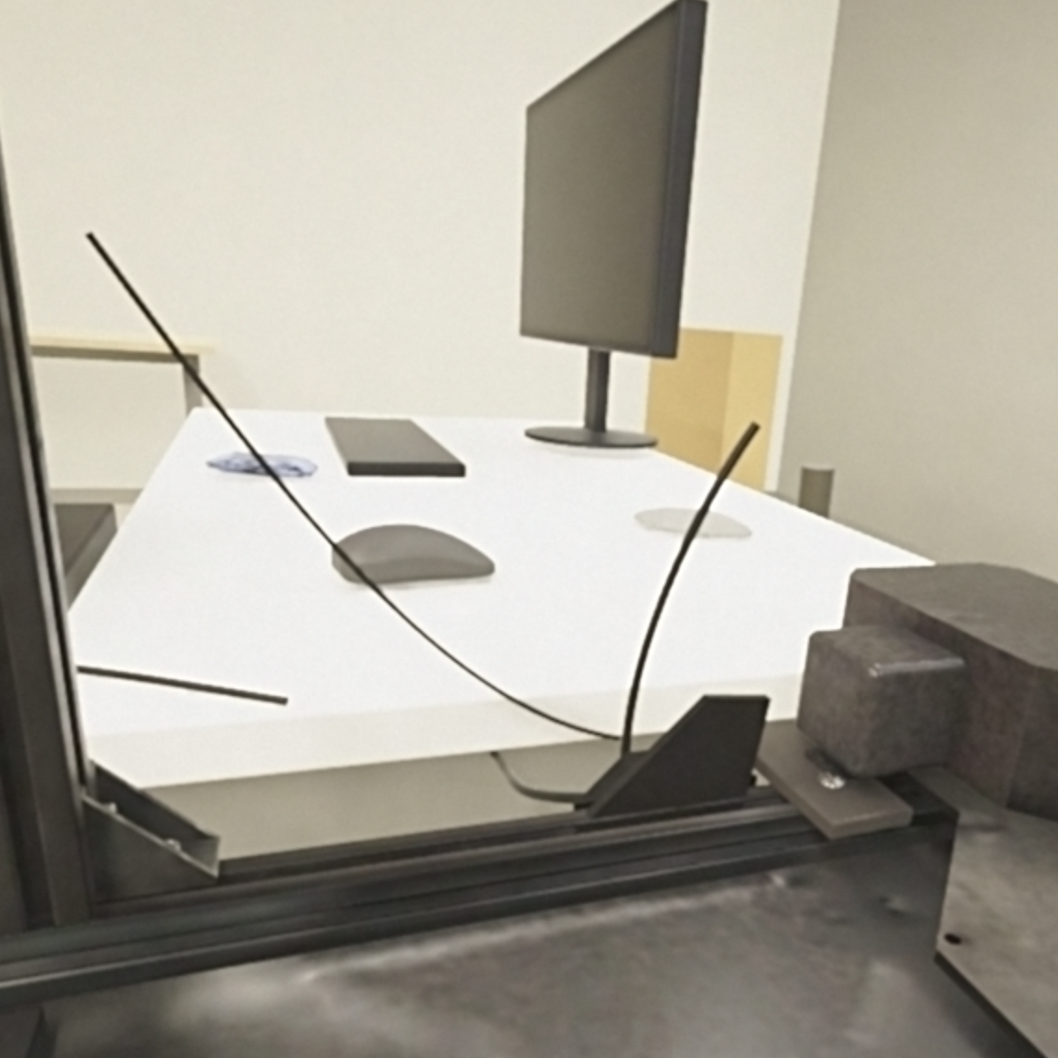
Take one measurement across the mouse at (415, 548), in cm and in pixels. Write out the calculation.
Physical size ≈ 4.2 cm
Opposite edges: (414, 523), (418, 582)
Apparent size = √((418 − 414)² + (582 − 523)²) = 59 px
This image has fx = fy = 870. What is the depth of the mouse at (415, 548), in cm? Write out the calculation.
Distance = focal length × physical size ÷ apparent size = 870 × 4.2 ÷ 59 = 61.9 cm
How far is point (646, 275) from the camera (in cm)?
98.0
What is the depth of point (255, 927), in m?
0.223
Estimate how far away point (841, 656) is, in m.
0.268
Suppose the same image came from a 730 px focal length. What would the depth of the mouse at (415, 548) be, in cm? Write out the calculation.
Distance = focal length × physical size ÷ apparent size = 730 × 4.2 ÷ 59 = 52.0 cm
